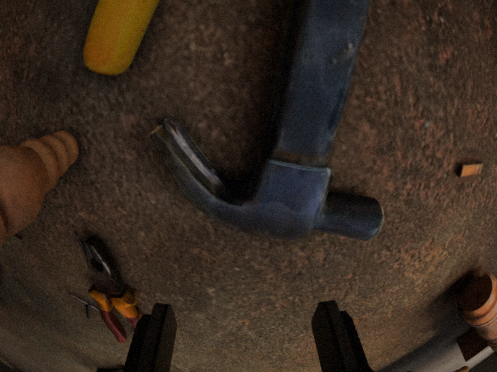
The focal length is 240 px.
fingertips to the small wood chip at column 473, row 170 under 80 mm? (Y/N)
N.
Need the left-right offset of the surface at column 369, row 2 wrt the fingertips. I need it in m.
Right 0.050 m.
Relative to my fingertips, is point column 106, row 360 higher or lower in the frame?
Lower.
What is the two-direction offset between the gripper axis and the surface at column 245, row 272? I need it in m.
Right 0.004 m / down 0.040 m.
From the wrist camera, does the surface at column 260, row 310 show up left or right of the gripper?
Right.
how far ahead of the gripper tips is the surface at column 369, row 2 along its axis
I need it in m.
~0.034 m.
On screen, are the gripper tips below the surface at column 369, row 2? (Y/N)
Y.
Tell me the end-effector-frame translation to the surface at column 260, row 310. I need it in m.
Right 0.019 m / down 0.096 m / forward 0.065 m.
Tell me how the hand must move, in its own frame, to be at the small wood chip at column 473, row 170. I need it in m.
Right 0.181 m / up 0.056 m / forward 0.052 m.
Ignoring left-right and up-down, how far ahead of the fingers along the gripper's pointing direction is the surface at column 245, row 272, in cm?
~6.5 cm.
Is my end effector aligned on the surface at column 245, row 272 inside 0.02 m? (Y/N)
N.
